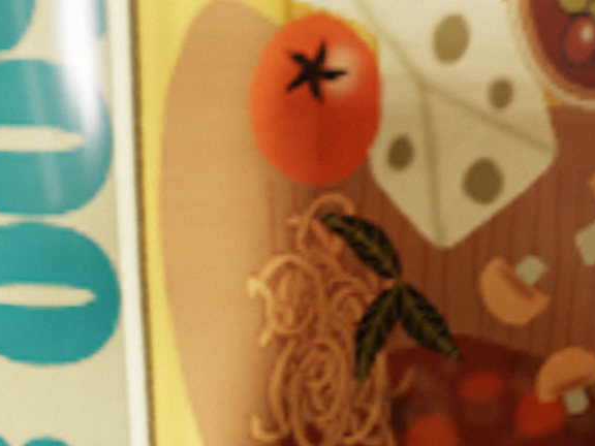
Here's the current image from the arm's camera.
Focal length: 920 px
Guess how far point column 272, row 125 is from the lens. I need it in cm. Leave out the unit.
6.6
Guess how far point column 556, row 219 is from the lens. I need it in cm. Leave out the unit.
7.1
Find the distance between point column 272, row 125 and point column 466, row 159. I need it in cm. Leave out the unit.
1.5
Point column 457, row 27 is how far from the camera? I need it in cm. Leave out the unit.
6.6
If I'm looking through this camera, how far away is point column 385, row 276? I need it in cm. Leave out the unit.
7.0
